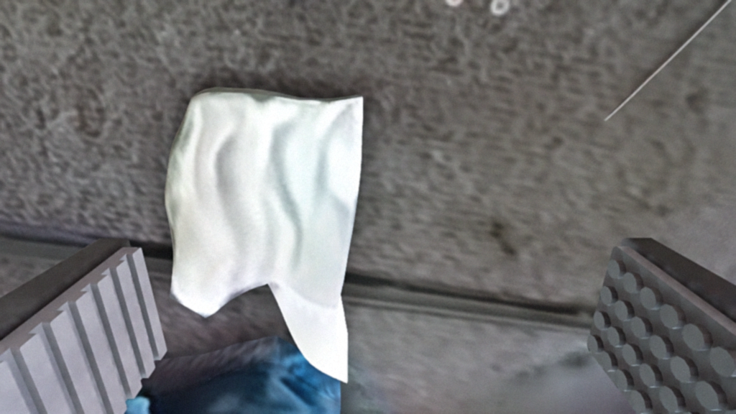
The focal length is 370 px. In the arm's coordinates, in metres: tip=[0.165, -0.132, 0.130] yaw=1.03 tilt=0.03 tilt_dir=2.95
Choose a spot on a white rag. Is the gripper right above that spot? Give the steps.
White rag: pixel (244, 167)
Where the gripper would land: (373, 170)
Error right in the image ≈ -0.048 m
Error up in the image ≈ 0.005 m
Image right, in the arm's axes = (cos(yaw), sin(yaw)) = (cos(1.03), sin(1.03)) = (0.515, 0.857)
Image up, in the arm's axes = (-sin(yaw), cos(yaw)) = (-0.857, 0.515)
Move = error right × image right + error up × image up = -0.048 × (0.515, 0.857) + 0.005 × (-0.857, 0.515) = (-0.029, -0.039) m
New position = tip + move = (0.165, -0.132) + (-0.029, -0.039) = (0.136, -0.171) m
Length of the move = √((-0.029)² + (-0.039)²) = 0.049 m
Lined up (within 0.02 m)? 0.049 ≥ 0.02, so no
